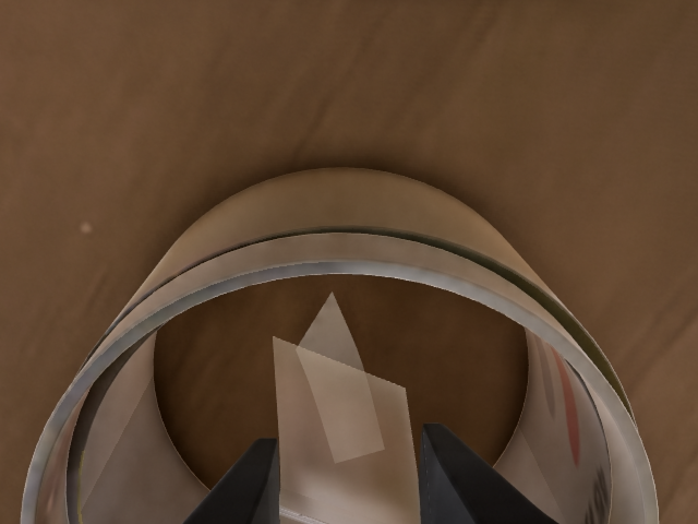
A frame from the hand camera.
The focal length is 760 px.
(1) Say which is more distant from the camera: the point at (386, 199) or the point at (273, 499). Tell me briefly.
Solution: Probably the point at (386, 199).
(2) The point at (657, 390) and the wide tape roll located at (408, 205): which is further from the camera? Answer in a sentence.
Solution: The point at (657, 390) is farther.
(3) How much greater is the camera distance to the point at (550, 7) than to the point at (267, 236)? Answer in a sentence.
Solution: The point at (550, 7) is 4.0 centimetres farther back.
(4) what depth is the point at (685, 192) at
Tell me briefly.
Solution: Estimated at 15.3 centimetres.
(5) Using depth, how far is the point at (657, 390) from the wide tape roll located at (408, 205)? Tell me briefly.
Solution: 8.1 centimetres or so.
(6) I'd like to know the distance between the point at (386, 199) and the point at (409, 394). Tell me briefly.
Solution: Approximately 5.7 centimetres.
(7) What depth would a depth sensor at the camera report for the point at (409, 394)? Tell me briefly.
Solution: About 16.4 centimetres from the camera.
